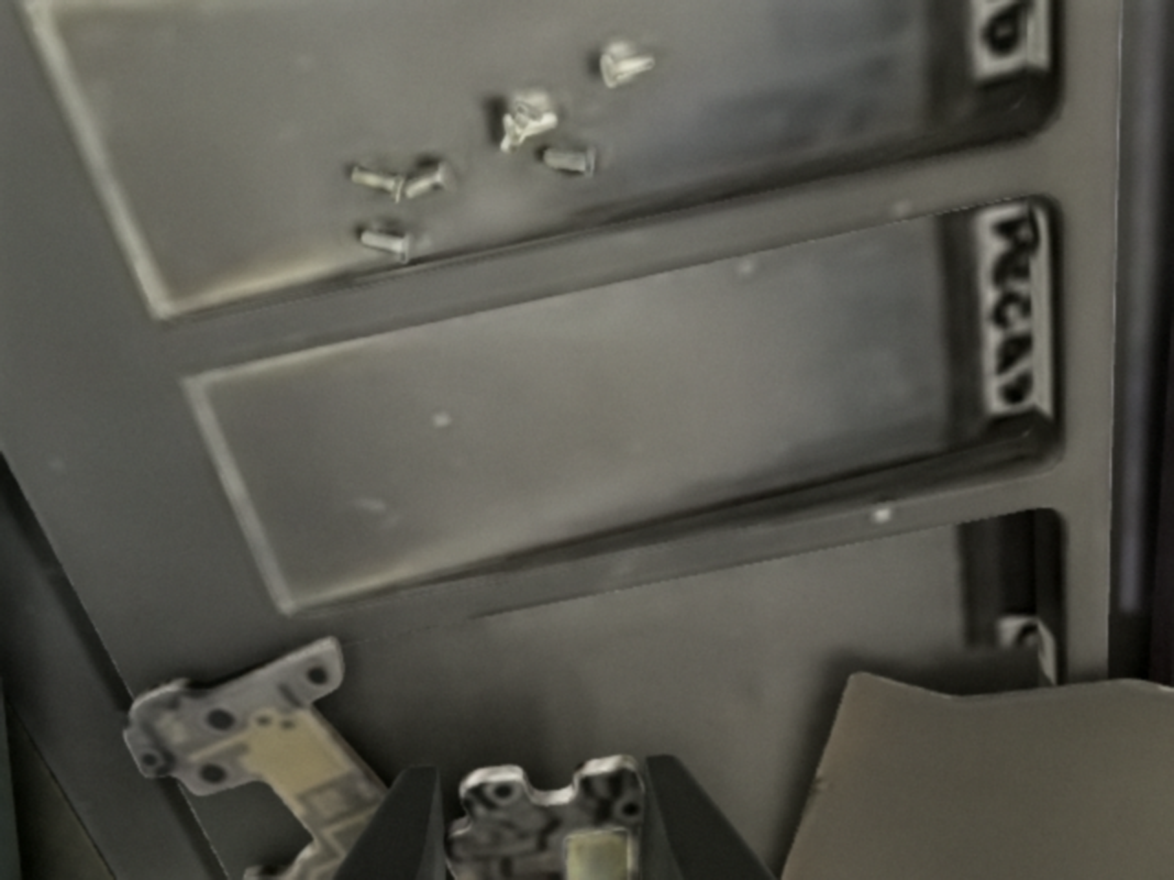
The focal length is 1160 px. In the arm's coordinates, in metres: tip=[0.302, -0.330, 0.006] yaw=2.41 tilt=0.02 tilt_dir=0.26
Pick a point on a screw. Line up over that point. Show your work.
Screw: pixel (358, 173)
Spot straight below the gripper: (541, 736)
Error right in the picture ≈ -0.012 m
Error up in the picture ≈ 0.058 m
Picture right, in the arm's axes = (cos(yaw), sin(yaw)) = (cos(2.41), sin(2.41)) = (-0.744, 0.668)
Picture up, in the arm's axes = (-sin(yaw), cos(yaw)) = (-0.668, -0.744)
Move = error right × picture right + error up × picture up = -0.012 × (-0.744, 0.668) + 0.058 × (-0.668, -0.744) = (-0.030, -0.051) m
New position = tip + move = (0.302, -0.330) + (-0.030, -0.051) = (0.272, -0.381) m
Distance to move = √((-0.030)² + (-0.051)²) = 0.059 m
Lined up before moving (within 0.02 m)? 0.059 ≥ 0.02, so no
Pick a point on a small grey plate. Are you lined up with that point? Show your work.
Small grey plate: pixel (210, 734)
Spot straight below the gripper: (541, 736)
Error right in the picture ≈ -0.030 m
Error up in the picture ≈ 0.007 m
Picture right, in the arm's axes = (cos(yaw), sin(yaw)) = (cos(2.41), sin(2.41)) = (-0.744, 0.668)
Picture up, in the arm's axes = (-sin(yaw), cos(yaw)) = (-0.668, -0.744)
Move = error right × picture right + error up × picture up = -0.030 × (-0.744, 0.668) + 0.007 × (-0.668, -0.744) = (0.018, -0.025) m
New position = tip + move = (0.302, -0.330) + (0.018, -0.025) = (0.320, -0.355) m
Distance to move = √(0.018² + (-0.025)²) = 0.031 m
Lined up (within 0.02 m)? 0.031 ≥ 0.02, so no
